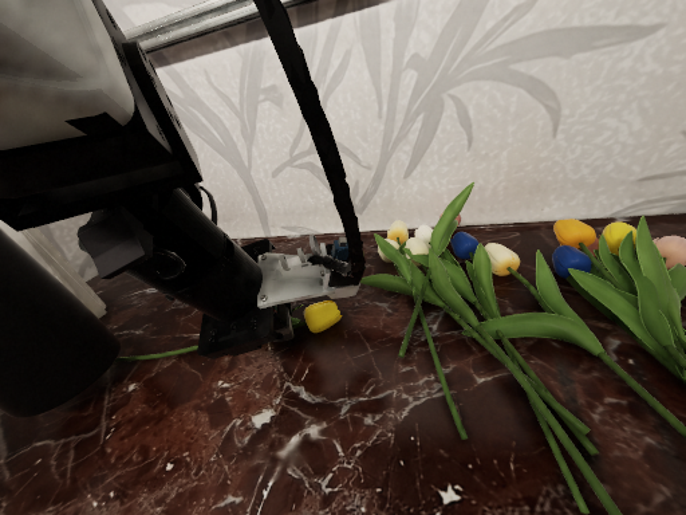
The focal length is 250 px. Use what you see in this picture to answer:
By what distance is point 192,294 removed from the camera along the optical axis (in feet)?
0.554

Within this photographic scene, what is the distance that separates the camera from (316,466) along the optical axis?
0.191 m

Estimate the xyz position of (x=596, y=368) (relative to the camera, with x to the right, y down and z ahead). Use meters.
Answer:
(0.218, 0.095, 0.216)

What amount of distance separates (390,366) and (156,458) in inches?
8.64

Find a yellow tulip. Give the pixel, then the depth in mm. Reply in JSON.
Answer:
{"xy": [326, 318], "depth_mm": 297}

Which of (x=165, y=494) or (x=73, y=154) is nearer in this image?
(x=73, y=154)

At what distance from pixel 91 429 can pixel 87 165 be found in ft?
0.964

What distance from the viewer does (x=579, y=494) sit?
0.150 m

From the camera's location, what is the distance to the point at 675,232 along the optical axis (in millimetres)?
347

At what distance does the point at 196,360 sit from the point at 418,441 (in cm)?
25.8

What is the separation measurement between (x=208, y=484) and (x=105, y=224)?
20.4 centimetres

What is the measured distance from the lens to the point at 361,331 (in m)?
0.295

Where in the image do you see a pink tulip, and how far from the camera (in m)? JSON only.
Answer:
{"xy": [673, 246], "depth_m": 0.279}

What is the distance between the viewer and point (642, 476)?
0.158 m

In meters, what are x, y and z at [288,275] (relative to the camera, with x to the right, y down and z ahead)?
(-0.046, 0.015, 0.215)

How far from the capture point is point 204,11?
38.6cm

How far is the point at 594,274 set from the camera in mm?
283

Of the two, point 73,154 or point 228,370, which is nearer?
point 73,154

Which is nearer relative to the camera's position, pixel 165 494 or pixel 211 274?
pixel 211 274
